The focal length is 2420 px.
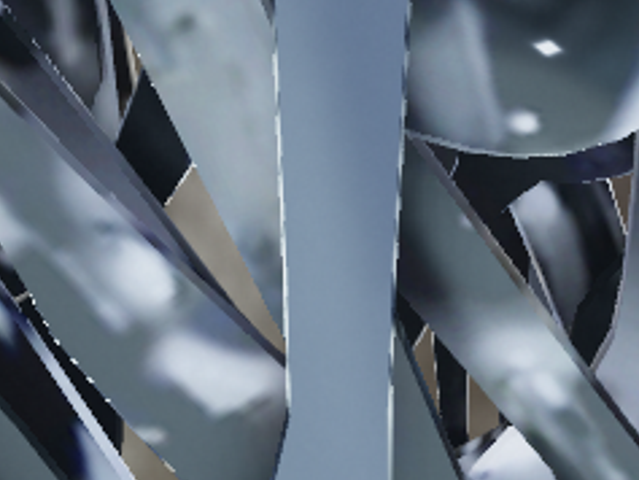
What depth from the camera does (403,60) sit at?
0.212 metres

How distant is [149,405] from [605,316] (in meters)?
0.052

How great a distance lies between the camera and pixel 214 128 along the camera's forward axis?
0.218 metres

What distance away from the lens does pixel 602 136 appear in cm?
22.4

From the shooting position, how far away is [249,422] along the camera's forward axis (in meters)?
0.238

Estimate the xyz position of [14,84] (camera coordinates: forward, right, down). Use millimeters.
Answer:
(232, -29, -15)

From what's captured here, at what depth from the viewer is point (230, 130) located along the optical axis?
0.218 meters

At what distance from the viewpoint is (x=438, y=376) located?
27.3cm

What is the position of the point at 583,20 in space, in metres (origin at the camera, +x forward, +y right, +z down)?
(0.215, 0.023, -0.019)

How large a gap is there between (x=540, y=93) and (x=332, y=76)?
0.76 inches

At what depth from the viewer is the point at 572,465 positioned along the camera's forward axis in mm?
246

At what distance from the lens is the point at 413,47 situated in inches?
8.43

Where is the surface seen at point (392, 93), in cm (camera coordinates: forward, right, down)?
(21.3, 0.6, -1.3)

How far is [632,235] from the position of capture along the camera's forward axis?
0.768 feet

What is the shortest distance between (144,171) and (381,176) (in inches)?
1.26
